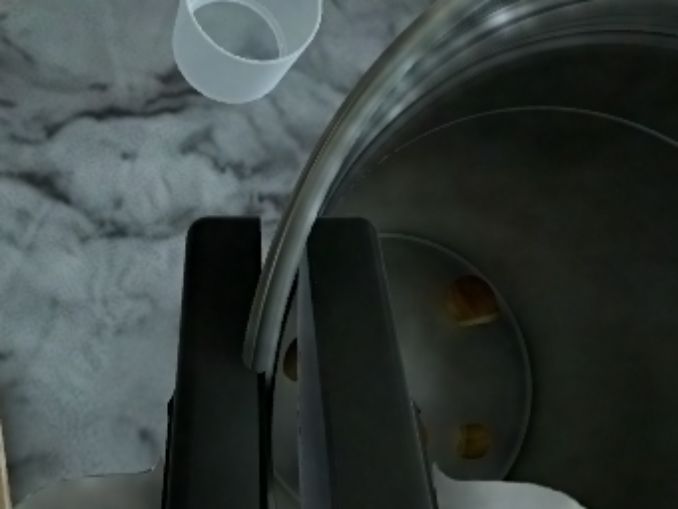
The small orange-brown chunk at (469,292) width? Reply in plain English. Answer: About 1.0 cm, judging by the image.
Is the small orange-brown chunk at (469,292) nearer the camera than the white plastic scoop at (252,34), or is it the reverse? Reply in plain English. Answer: Looks like the small orange-brown chunk.
